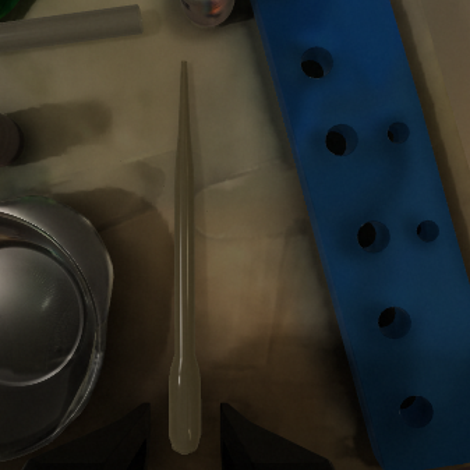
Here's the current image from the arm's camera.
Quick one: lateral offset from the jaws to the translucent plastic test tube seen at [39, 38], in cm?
Left by 5.8 cm
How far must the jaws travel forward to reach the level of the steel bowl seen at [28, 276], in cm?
About 1.7 cm
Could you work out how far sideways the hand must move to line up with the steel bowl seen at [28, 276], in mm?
Left by 66 mm
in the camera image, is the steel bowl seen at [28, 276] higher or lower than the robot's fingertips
Higher
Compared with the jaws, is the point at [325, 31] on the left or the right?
Right
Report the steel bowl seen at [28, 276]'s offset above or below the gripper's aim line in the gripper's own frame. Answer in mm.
Up by 52 mm
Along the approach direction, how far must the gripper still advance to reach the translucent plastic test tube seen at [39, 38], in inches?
About 0.8 in
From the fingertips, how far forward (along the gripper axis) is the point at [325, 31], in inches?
About 0.2 in
